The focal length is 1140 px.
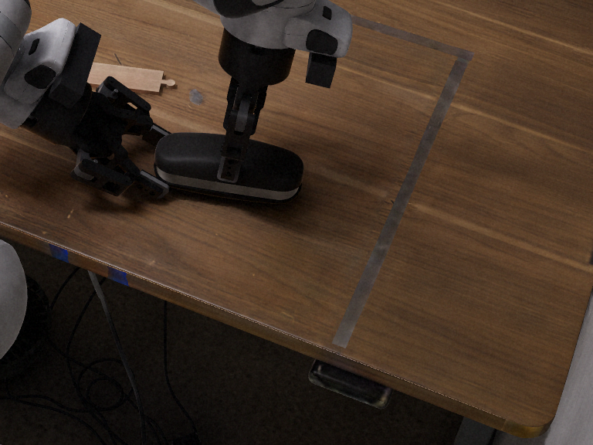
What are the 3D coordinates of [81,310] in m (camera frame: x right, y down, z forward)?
(-0.411, 0.169, 2.185)

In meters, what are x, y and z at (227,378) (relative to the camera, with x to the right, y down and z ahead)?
(-0.128, 0.289, 2.120)

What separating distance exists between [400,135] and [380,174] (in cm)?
6.9

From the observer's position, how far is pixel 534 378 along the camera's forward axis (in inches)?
44.93

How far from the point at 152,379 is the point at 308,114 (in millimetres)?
909

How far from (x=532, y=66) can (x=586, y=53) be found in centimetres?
8.0

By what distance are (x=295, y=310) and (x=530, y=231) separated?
288 mm

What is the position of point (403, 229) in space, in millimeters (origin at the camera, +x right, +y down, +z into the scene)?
(117, 7, 1248)

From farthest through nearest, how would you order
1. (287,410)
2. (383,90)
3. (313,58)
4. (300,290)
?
1. (287,410)
2. (383,90)
3. (300,290)
4. (313,58)

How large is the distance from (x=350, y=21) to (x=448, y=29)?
353mm

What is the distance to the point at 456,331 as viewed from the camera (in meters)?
1.168

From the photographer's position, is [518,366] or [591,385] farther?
[518,366]

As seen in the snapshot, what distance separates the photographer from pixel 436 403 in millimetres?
1136

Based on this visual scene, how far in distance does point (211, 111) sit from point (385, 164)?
0.214 metres

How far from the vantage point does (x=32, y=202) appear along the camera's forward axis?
4.023 ft

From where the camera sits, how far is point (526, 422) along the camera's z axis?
110.8 cm

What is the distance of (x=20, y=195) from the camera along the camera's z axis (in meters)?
1.231

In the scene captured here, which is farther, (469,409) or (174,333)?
(174,333)

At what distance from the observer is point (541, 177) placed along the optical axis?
1315 mm

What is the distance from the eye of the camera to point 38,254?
226.0 centimetres

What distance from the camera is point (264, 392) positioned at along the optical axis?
2.108 meters

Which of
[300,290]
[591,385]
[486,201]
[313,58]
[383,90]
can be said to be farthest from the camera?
[383,90]

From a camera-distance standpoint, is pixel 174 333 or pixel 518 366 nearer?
pixel 518 366
